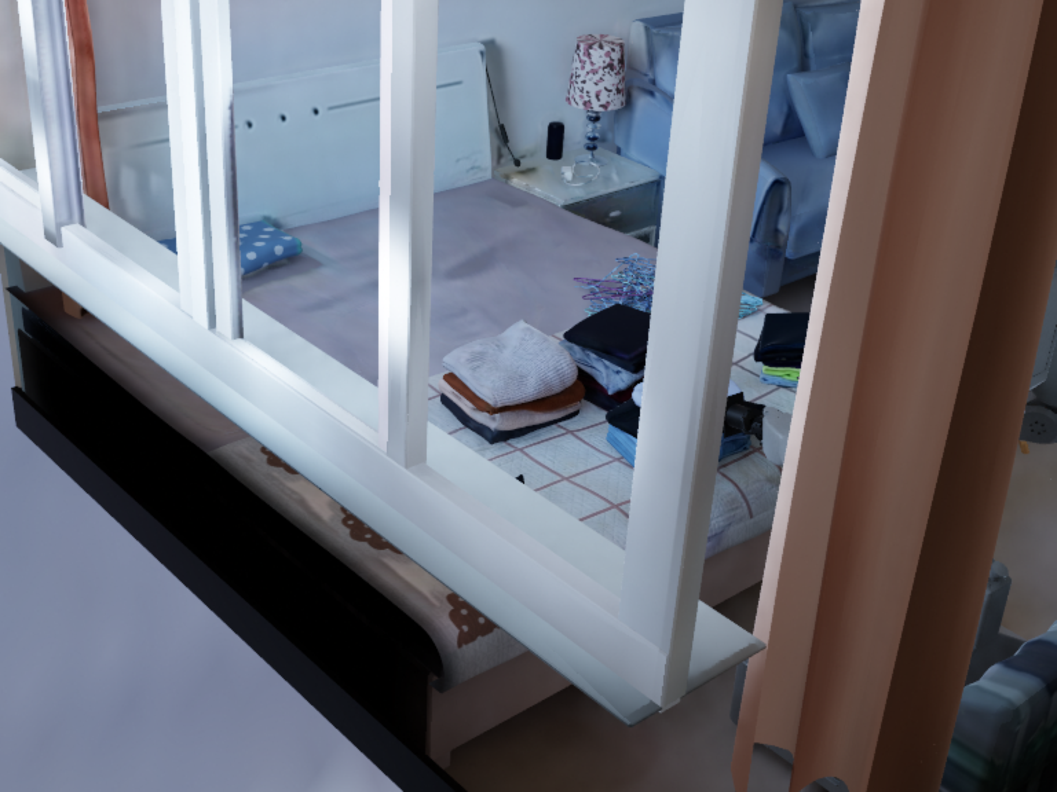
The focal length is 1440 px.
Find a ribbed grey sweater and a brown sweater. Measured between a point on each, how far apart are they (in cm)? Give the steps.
Ribbed grey sweater: pixel (527, 354), depth: about 375.2 cm
Brown sweater: pixel (566, 395), depth: about 378.5 cm
Gap in the image plane: about 14.7 cm
Depth gap = 378.5 - 375.2 = 3.3 cm
Total distance = sqrt(gap in the image plane^2 + depth gap^2) = sqrt(14.7^2 + 3.3^2) = 15.1 cm
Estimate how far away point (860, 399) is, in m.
2.155
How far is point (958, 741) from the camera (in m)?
2.585
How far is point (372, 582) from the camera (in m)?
3.145
